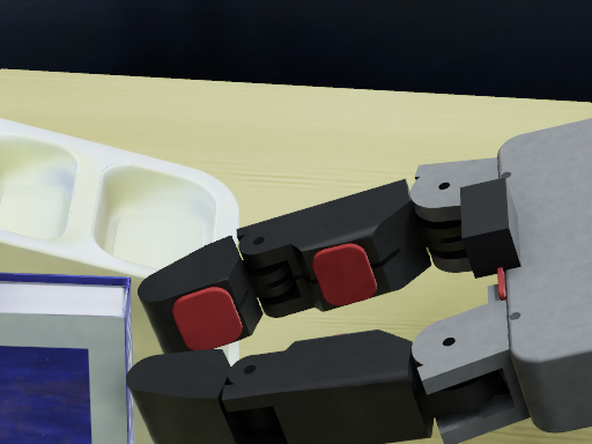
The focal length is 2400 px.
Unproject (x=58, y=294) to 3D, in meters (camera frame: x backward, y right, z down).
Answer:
(-1.151, -0.114, 0.035)

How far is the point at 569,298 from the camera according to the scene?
3.509 feet

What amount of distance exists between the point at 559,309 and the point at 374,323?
0.449 metres

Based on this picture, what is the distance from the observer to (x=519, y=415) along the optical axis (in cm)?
107.9

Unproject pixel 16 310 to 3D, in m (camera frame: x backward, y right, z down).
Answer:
(-1.139, -0.133, 0.042)

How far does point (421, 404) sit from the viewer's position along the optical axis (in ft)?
3.535

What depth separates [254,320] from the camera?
1192mm

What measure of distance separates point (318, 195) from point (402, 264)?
442 millimetres

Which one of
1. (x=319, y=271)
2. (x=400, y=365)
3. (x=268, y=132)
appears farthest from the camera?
(x=268, y=132)

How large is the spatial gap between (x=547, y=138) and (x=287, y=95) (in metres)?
0.561

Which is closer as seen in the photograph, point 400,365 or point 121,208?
point 400,365

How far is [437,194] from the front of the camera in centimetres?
116.7

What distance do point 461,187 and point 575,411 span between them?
0.126 metres

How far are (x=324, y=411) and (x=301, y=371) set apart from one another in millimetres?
21

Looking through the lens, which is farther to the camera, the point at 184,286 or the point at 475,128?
the point at 475,128

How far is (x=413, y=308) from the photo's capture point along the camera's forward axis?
1.522m

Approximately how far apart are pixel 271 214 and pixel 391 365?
0.535 m

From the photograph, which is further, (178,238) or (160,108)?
(160,108)

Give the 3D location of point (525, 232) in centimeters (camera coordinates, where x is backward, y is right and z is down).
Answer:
(-111.8, 10.7, 0.5)

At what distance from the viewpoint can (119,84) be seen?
1.724 metres

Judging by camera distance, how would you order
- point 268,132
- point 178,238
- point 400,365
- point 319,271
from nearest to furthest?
point 400,365 < point 319,271 < point 178,238 < point 268,132

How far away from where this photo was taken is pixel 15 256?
1297mm

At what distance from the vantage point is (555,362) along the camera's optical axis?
1043mm
